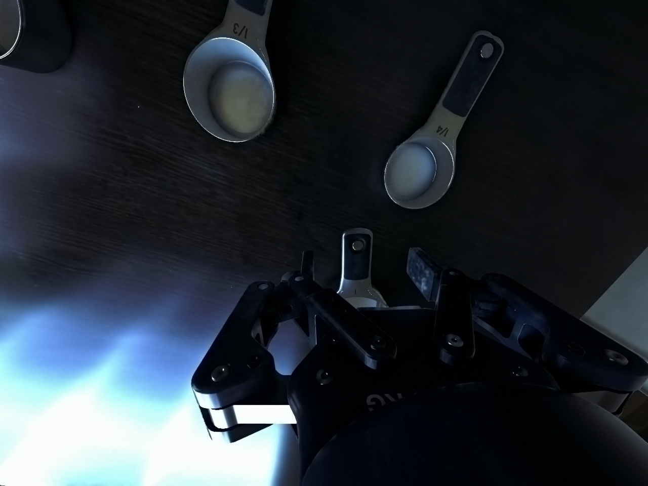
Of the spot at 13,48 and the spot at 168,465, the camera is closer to the spot at 13,48.
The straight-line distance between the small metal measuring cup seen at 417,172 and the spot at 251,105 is 16 centimetres.
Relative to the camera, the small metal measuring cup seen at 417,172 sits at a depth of 21 centimetres.
